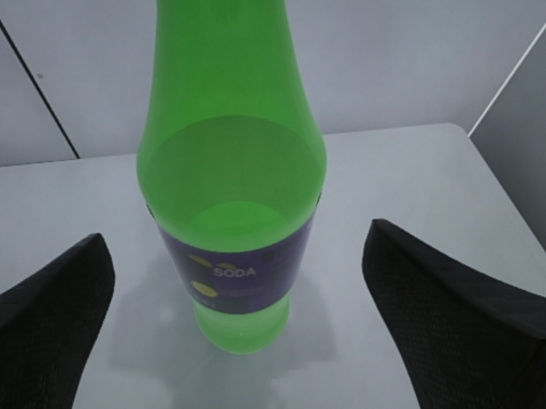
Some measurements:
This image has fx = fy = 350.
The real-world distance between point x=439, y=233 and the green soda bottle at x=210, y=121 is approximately twenty-seven centimetres.
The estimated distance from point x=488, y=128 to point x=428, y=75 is ten centimetres.
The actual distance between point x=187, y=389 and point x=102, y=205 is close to seventeen centimetres.
